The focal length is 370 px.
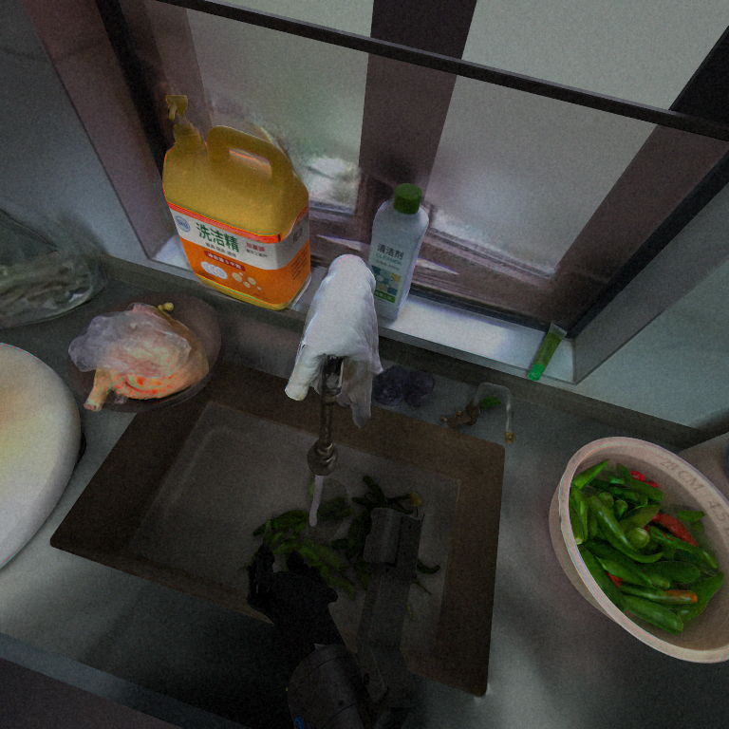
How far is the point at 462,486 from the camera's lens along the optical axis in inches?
32.49

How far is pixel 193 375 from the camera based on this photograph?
623 millimetres

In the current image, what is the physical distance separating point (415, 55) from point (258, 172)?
0.244m

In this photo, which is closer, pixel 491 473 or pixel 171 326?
pixel 171 326

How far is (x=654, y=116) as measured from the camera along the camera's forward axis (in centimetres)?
43.2

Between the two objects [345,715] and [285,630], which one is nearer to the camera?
[345,715]

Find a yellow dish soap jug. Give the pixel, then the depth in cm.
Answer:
[232,251], 58.0 cm

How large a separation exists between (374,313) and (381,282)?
0.292 meters

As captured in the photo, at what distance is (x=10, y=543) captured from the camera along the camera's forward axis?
1.627ft

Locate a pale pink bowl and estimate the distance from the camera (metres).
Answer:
(663,503), 0.571 metres

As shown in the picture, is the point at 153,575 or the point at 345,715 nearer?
the point at 345,715

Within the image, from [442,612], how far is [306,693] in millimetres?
532

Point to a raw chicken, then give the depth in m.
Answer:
(159, 364), 0.596 m

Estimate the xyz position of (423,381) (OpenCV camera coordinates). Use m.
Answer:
(0.109, 0.030, 0.684)

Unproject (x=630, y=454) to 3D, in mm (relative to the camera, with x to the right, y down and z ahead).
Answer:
(432, 146, 606)

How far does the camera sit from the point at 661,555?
0.514 meters

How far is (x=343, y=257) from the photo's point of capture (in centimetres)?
37.9

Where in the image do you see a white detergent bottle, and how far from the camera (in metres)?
(394, 243), 0.573 metres

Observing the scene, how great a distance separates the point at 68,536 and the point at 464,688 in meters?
0.619

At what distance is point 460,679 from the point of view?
563 mm

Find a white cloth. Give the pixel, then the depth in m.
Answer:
[336, 308], 0.339 m

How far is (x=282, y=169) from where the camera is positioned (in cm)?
49.9
